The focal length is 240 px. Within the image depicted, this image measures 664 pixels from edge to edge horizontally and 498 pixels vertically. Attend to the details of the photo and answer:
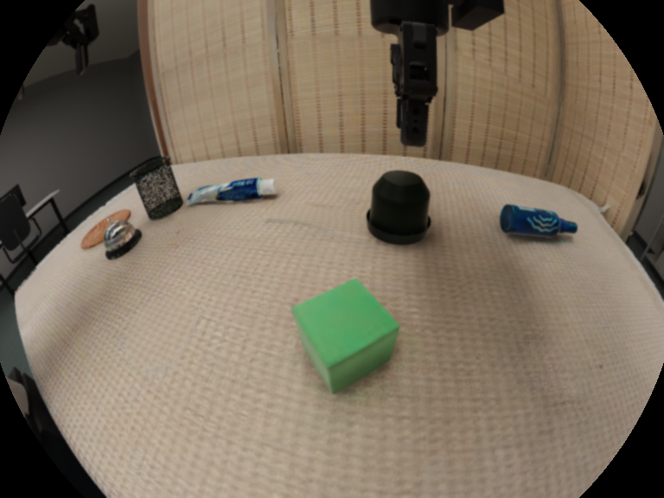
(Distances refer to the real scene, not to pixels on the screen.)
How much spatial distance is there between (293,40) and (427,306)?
72.3 cm

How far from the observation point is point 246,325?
0.663ft

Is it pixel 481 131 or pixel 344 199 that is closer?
pixel 344 199

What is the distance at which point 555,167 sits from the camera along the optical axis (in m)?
0.57

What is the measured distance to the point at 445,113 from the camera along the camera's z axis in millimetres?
566

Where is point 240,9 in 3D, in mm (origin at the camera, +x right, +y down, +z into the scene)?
(-268, -701, 423)

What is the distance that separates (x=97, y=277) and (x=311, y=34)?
747 millimetres

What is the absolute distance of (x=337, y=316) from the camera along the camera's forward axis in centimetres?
14.7

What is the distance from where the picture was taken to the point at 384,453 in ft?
0.37

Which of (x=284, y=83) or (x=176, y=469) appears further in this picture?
(x=284, y=83)

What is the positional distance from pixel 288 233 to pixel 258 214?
78 mm

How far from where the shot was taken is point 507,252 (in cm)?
25.2

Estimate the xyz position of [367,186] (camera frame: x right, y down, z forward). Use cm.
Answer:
(6.1, -11.0, 41.1)

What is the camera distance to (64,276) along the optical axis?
26.7 cm

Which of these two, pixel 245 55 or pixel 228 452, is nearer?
pixel 228 452

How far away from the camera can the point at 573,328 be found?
15.2cm

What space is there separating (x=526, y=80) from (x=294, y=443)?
0.97 m
